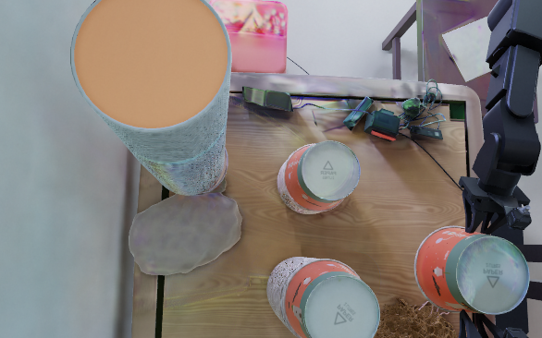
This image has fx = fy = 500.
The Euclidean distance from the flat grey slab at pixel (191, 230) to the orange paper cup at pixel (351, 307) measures 0.49 meters.
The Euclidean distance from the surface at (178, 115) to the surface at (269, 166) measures 0.82 meters.
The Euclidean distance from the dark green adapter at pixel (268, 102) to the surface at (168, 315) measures 0.60 meters.
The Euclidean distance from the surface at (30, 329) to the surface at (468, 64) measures 1.62 meters.
